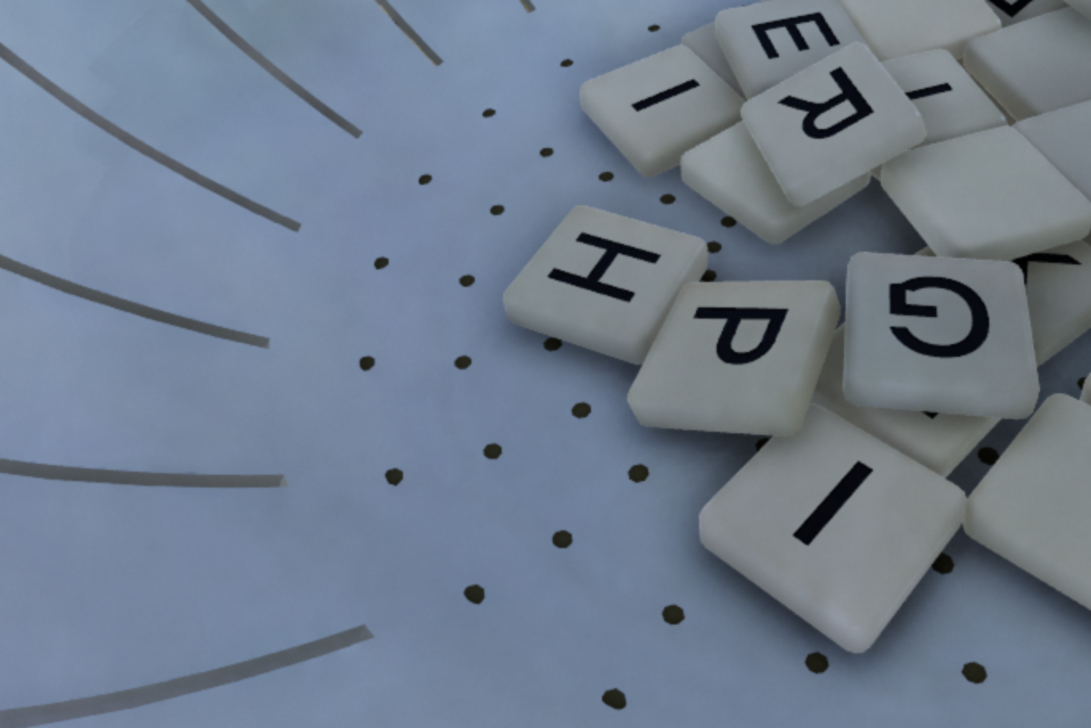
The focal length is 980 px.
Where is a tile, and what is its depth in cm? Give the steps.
Position in the image: (806, 515)
Edge pixels: (751, 458), (918, 580)
Span in pixels = √((918 − 751)² + (580 − 458)²) = 207 px
True span ≈ 1.9 cm
Distance from the camera = focal length × true span ÷ span in pixels = 980 × 1.9 ÷ 207 = 9.0 cm
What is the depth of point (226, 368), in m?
0.099
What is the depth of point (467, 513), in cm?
9.7
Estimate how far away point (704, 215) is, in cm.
13.1
